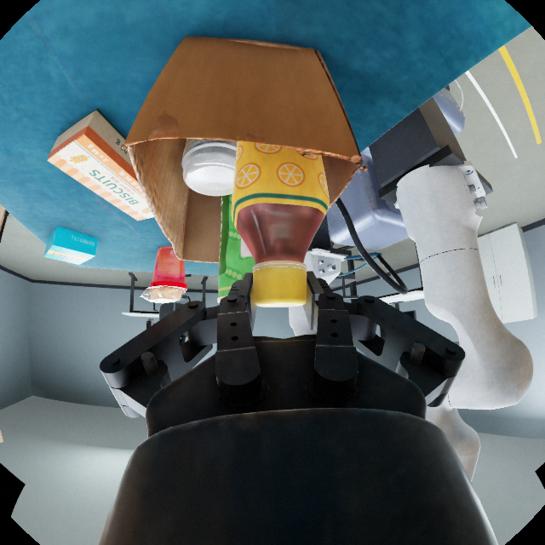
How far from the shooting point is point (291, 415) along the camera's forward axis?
0.094ft

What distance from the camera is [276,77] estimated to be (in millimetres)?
136

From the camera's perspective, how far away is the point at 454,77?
0.16m

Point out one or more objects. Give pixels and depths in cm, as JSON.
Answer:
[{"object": "red plastic container", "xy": [168, 256], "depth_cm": 66.5}, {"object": "cardboard box", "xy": [253, 100], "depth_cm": 12.1}, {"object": "yellow tea bottle", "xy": [297, 208], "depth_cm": 12.7}, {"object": "blue cracker box", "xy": [82, 248], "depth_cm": 52.0}]

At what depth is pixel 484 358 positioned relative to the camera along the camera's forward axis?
0.747 ft

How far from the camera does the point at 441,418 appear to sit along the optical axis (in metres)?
0.27

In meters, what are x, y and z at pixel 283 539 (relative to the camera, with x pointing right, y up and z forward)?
(0.001, -0.024, 0.013)

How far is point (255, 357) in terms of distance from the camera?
6.6cm

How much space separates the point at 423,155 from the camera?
308 mm

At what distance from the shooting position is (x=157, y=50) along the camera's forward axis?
0.14m

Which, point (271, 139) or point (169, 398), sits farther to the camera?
point (271, 139)

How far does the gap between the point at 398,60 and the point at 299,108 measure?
0.16m

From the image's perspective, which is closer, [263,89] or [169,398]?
[169,398]

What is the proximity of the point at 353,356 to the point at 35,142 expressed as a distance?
44.0 centimetres

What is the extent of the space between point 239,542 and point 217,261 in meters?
0.32

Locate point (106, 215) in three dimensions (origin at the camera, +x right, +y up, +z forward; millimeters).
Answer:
(-367, 127, 452)

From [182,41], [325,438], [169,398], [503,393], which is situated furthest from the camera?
[503,393]

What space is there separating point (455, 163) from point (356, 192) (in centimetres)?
26.1
